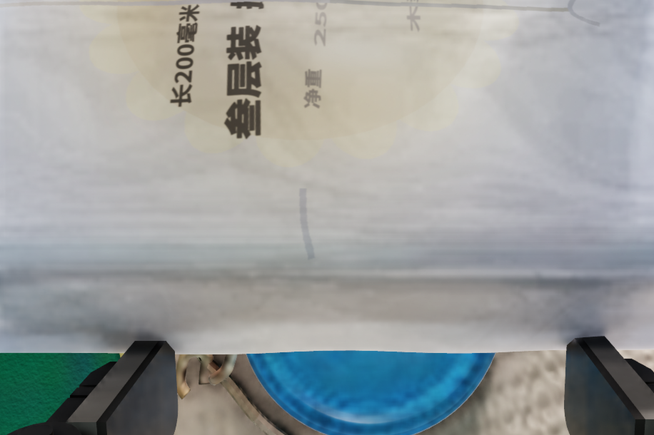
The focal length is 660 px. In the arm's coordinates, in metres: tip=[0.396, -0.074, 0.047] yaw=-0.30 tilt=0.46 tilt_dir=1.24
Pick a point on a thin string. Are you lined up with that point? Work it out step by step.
Thin string: at (272, 430)
Going straight down, the gripper lands at: (366, 372)
Offset right in the image ≈ -0.036 m
Offset up in the image ≈ -0.022 m
Image right, in the arm's axes = (cos(yaw), sin(yaw)) = (cos(-0.30), sin(-0.30)) = (0.955, -0.296)
Image up, in the arm's axes = (-sin(yaw), cos(yaw)) = (0.296, 0.955)
Move = offset right · image right + offset up · image up = -0.036 · (0.955, -0.296) + (-0.022) · (0.296, 0.955) = (-0.041, -0.010) m
Goal = tip + move = (0.396, -0.074) + (-0.041, -0.010) = (0.355, -0.084) m
Distance to move = √((-0.041)² + (-0.010)²) = 0.042 m
Lined up (within 0.02 m)? 0.042 ≥ 0.02, so no
